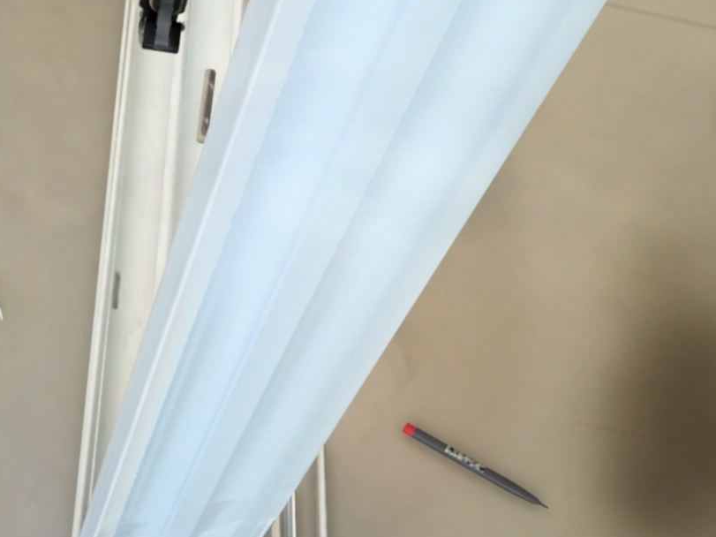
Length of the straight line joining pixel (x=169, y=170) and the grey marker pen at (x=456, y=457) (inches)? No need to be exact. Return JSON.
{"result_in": 12}

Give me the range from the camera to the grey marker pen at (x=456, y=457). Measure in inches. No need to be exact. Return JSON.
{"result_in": 58}

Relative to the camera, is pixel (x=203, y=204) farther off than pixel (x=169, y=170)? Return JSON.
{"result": false}

